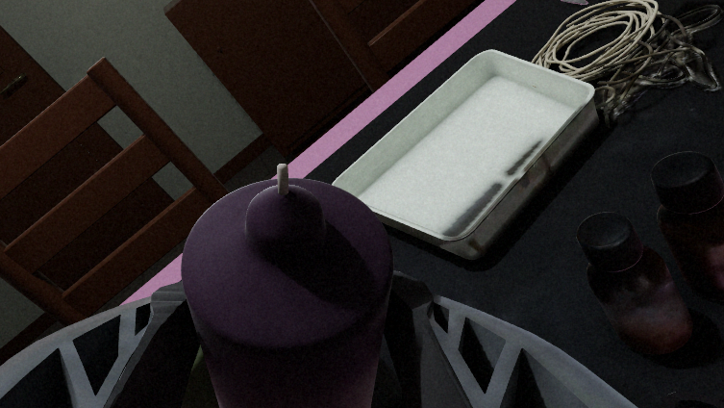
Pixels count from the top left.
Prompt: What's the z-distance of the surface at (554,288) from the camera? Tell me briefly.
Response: That's 11.5 inches.

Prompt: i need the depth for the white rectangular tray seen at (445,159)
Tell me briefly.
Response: Around 16.7 inches.

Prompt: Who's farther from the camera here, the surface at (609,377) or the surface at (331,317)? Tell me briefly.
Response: The surface at (609,377) is the more distant one.

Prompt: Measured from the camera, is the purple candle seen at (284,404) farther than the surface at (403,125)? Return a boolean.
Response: false

